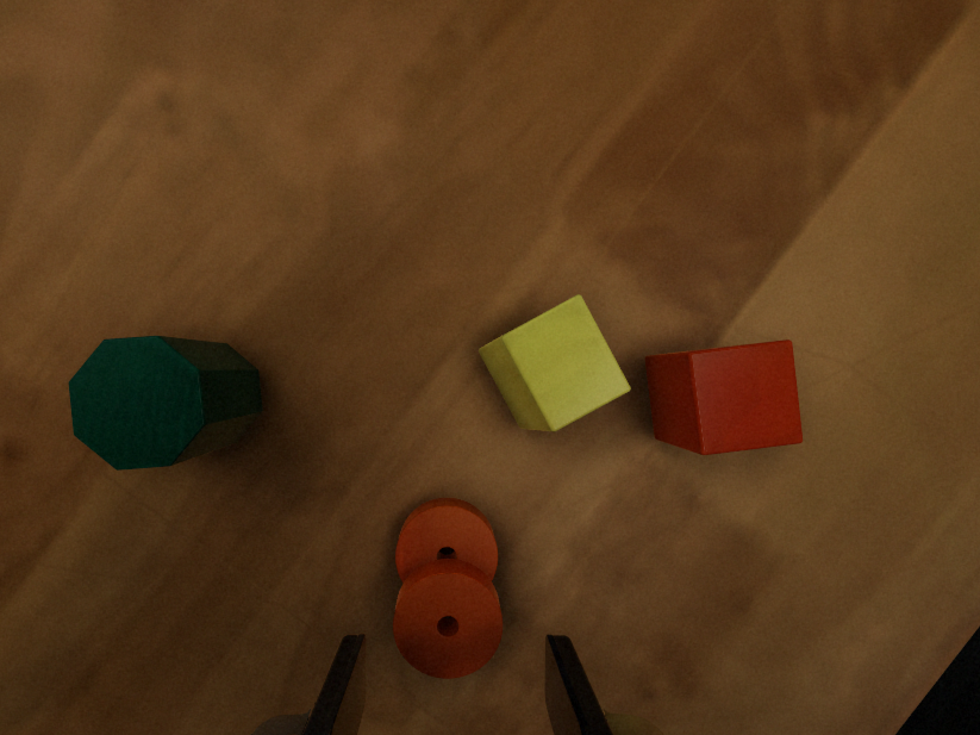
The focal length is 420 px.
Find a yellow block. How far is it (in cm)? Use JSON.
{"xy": [557, 385], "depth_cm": 12.9}
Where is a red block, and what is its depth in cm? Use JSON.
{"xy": [735, 403], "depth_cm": 12.9}
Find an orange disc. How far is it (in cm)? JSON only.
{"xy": [425, 622], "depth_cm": 13.8}
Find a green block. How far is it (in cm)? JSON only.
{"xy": [133, 403], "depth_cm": 11.8}
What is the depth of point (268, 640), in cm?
15.8
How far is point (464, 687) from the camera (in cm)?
15.9
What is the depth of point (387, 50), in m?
0.155
